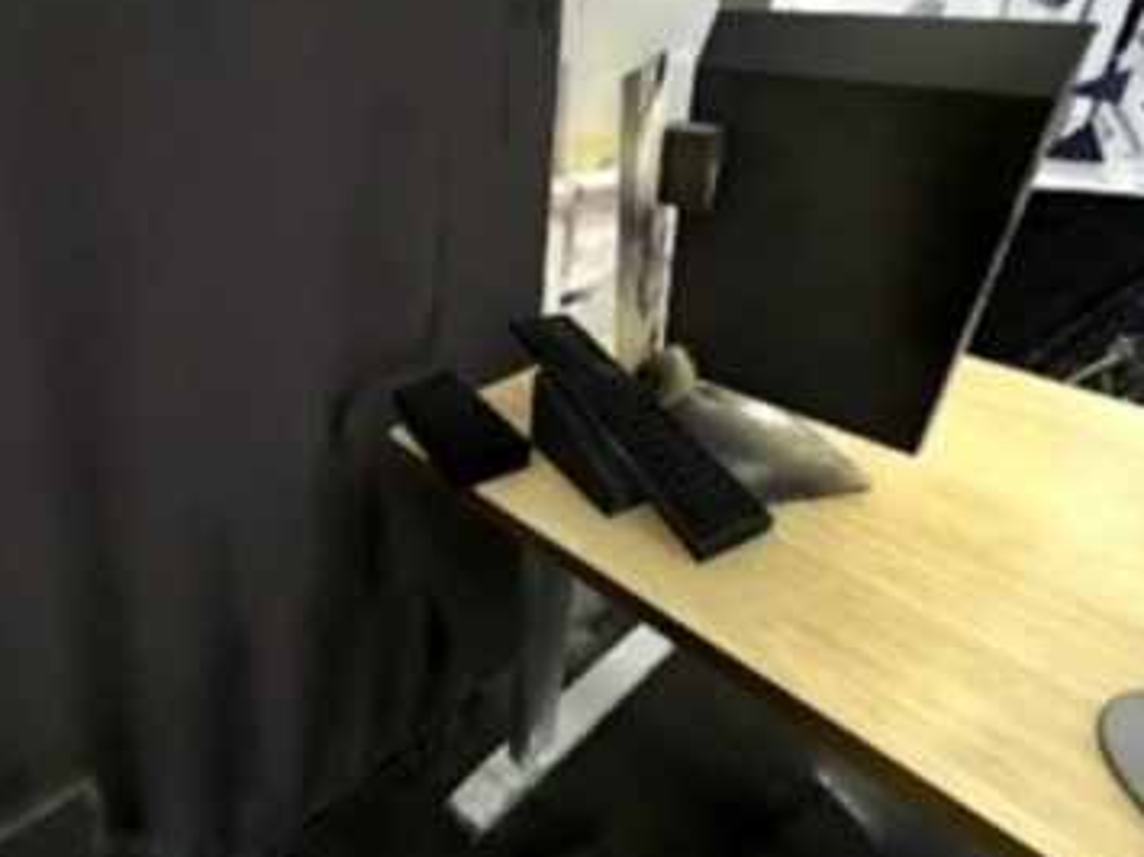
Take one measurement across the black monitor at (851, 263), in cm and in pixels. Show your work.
Physical size ≈ 41.8 cm
Endpoints: (842, 495), (861, 13)
Size in the image = √((861 - 842)² + (495 - 13)²) = 482 px
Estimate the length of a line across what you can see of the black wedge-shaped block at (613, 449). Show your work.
Physical size ≈ 12.3 cm
Endpoints: (576, 488), (660, 402)
Size in the image = √((660 - 576)² + (488 - 402)²) = 120 px
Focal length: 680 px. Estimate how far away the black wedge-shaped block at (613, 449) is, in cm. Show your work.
Depth = focal length × physical size / size in the image = 680 × 12.3 / 120 = 69.7 cm
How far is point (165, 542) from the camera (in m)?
0.69
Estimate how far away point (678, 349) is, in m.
0.77
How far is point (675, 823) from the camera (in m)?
1.20
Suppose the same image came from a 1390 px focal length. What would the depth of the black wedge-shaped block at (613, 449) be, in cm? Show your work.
Depth = focal length × physical size / size in the image = 1390 × 12.3 / 120 = 142.5 cm
